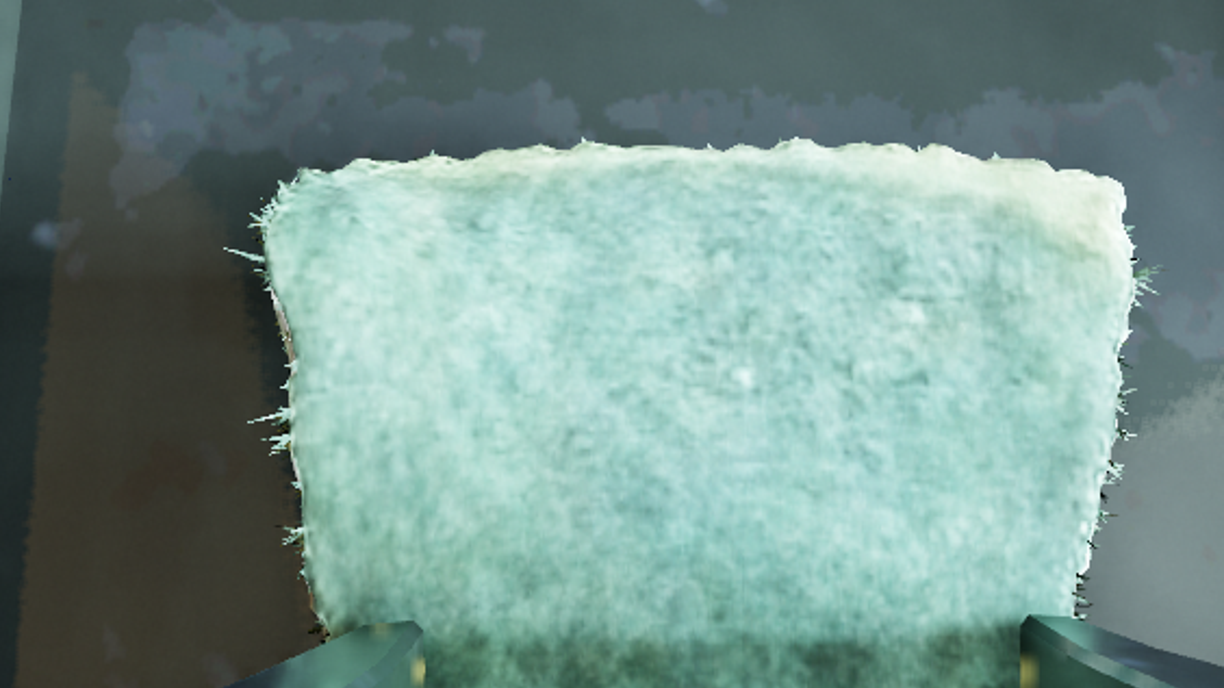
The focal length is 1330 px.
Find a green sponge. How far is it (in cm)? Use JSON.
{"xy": [903, 406], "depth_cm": 8.0}
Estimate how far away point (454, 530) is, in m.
0.079
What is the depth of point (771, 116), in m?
0.133
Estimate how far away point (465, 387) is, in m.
0.079
